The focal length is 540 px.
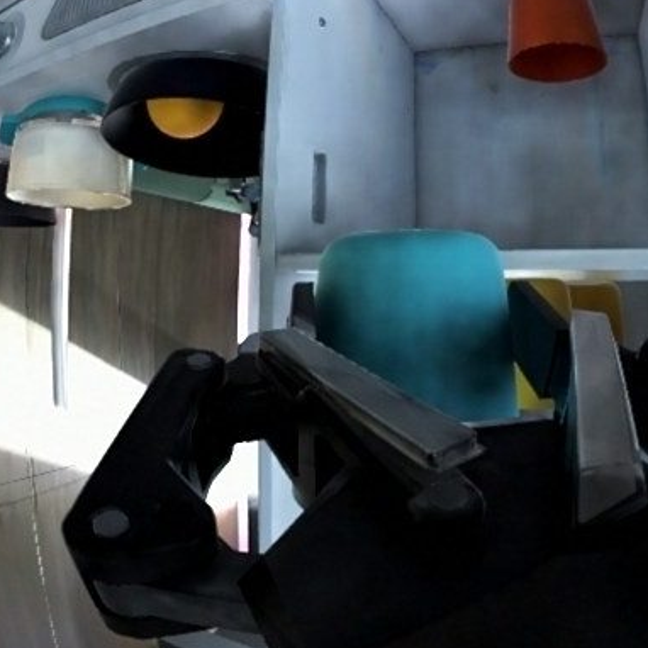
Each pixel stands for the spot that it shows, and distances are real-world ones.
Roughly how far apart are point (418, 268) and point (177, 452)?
0.079 m

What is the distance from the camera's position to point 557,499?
7.9cm

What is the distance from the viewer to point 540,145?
462mm

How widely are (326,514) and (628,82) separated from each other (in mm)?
513

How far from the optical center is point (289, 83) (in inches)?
10.96

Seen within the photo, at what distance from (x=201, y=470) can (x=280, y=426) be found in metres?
0.021

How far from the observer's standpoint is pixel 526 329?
0.150m

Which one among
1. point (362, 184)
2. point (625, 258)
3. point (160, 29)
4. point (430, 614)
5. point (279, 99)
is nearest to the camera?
point (430, 614)

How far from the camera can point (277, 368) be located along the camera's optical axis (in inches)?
4.41

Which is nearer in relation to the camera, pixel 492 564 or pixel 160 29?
pixel 492 564

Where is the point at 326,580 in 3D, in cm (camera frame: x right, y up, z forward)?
(0.0, -3.5, 6.8)

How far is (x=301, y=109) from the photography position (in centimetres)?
29.3

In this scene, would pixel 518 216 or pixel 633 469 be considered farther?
pixel 518 216

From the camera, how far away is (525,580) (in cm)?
4.3

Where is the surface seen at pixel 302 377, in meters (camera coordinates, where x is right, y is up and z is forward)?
(-0.004, -0.010, 0.098)

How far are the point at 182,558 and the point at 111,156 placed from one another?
437mm

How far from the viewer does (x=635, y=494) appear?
0.217 ft
